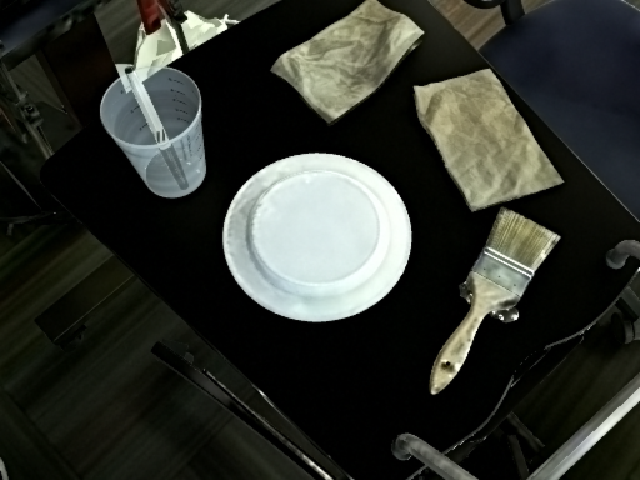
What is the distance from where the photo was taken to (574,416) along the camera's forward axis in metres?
1.289

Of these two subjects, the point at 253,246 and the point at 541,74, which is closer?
the point at 253,246

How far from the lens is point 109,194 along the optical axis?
711mm

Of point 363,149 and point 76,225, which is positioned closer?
point 363,149

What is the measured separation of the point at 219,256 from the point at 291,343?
0.117m

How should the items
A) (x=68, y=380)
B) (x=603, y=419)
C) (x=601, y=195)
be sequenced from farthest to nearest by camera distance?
1. (x=68, y=380)
2. (x=601, y=195)
3. (x=603, y=419)

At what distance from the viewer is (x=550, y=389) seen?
1.313m

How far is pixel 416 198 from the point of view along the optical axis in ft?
2.316

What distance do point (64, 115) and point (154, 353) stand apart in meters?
0.589

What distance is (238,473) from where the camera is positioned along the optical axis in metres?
1.248

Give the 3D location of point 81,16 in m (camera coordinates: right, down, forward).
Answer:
(-0.259, -0.243, 0.736)

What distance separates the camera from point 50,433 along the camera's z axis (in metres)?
1.283

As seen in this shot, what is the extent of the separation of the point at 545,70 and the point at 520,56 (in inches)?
1.73

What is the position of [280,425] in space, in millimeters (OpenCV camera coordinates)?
(-75, 353, 1286)

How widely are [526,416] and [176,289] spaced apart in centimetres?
87.4

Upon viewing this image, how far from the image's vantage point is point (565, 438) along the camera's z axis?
127.1 cm

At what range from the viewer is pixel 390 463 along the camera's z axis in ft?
1.926
